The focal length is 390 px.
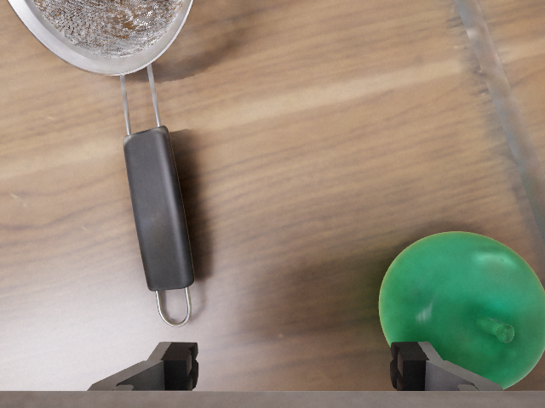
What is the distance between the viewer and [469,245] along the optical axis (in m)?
0.161

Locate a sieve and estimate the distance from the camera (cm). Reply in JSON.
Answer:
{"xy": [174, 263], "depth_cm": 21.7}

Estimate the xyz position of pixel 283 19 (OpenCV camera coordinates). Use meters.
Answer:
(0.008, -0.119, 0.252)

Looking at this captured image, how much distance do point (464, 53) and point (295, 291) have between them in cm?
18.3

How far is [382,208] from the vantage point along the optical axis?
232 mm

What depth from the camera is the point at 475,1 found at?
0.248 metres

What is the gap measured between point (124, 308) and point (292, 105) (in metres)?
0.157

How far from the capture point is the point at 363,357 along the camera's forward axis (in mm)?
221

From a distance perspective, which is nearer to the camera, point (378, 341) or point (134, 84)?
point (378, 341)

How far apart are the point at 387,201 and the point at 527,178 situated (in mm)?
86

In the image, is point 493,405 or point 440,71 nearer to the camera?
point 493,405

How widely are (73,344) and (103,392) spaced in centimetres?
13.9

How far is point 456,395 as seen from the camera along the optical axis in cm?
10.4

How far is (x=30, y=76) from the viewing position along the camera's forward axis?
255mm

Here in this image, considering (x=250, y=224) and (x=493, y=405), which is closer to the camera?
(x=493, y=405)

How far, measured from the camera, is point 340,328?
22.4 cm

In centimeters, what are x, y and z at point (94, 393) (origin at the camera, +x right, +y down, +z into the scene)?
(-4.8, 5.2, 11.0)

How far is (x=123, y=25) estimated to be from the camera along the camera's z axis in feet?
0.833
